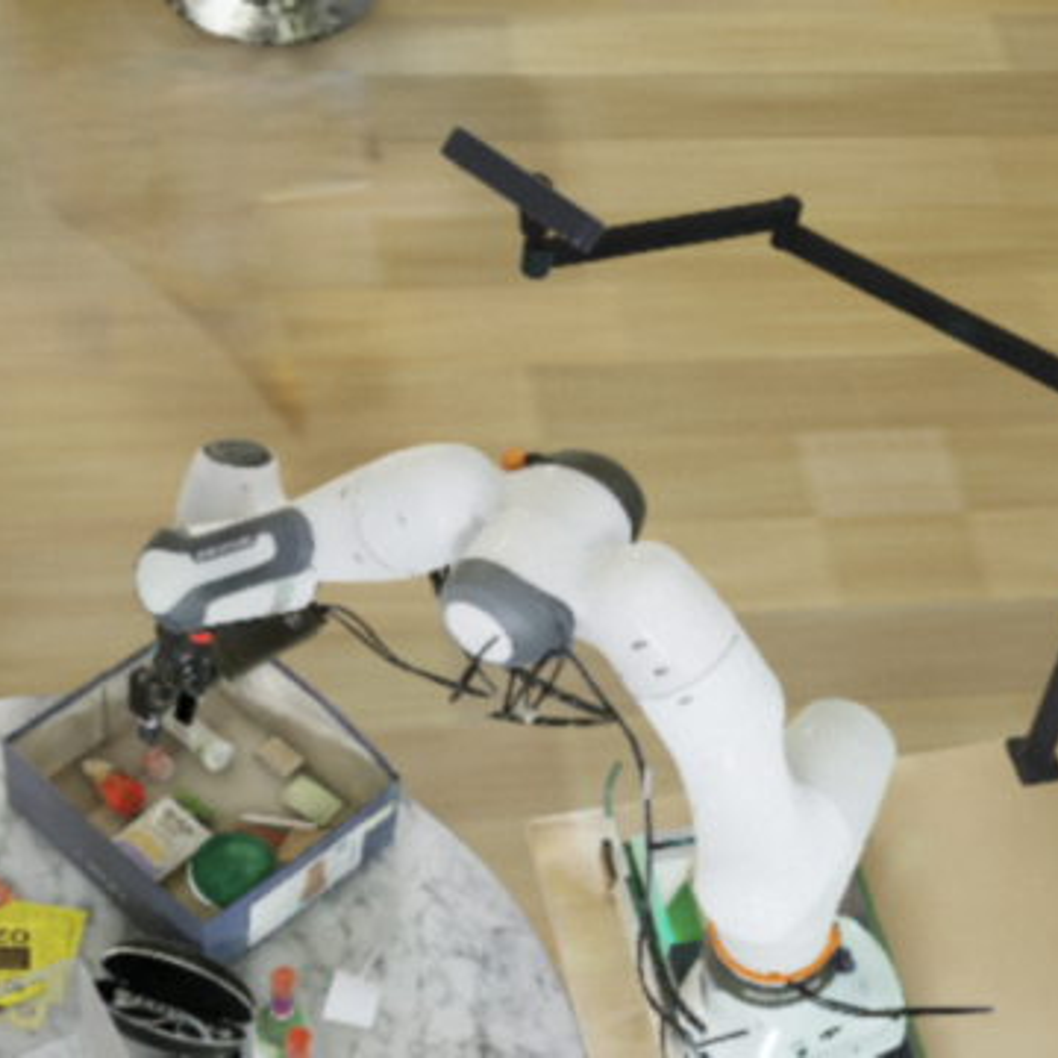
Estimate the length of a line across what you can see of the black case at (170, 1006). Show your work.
Real size: about 10.1 cm
Edge pixels: (154, 1048), (194, 949)
Apparent size = sqrt((194 - 154)^2 + (1048 - 949)^2) = 107 px
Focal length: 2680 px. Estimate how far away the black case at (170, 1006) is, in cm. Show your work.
Distance from the camera = focal length * real size / apparent size = 2680 * 10.1 / 107 = 253.0 cm
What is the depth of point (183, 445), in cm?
412.9
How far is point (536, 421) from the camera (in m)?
4.255
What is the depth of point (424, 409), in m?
4.241
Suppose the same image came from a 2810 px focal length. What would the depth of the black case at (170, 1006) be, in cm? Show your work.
Distance from the camera = focal length * real size / apparent size = 2810 * 10.1 / 107 = 265.2 cm
